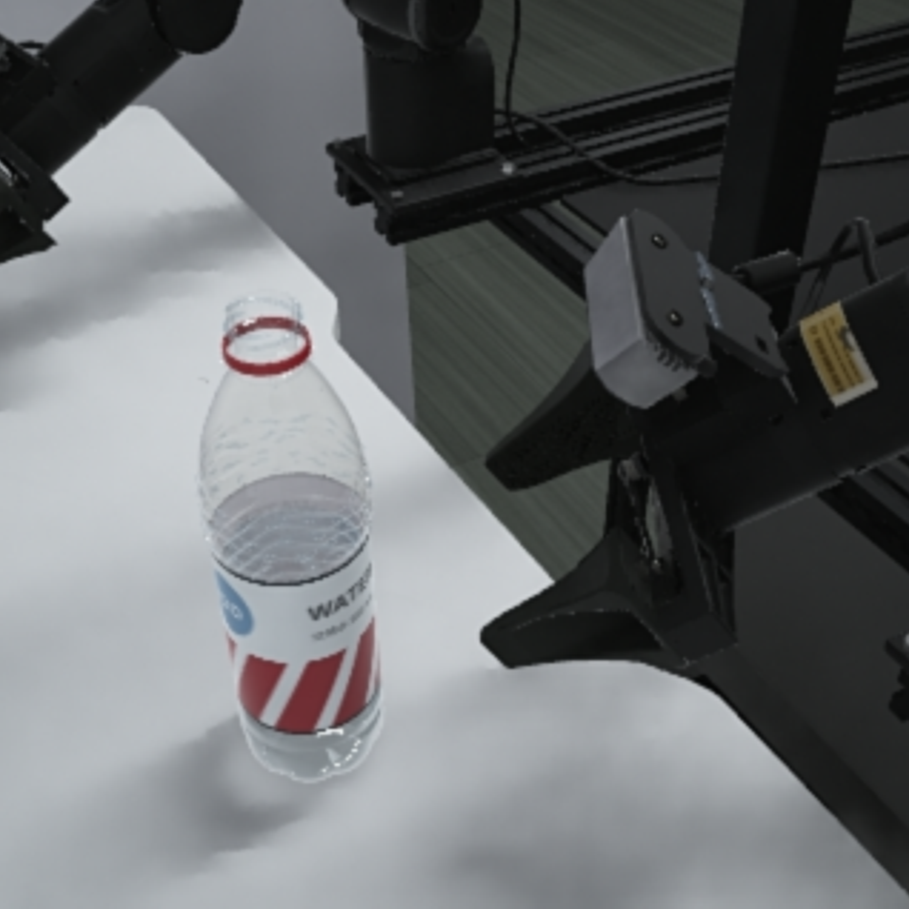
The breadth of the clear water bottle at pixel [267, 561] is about 2.4 inches.
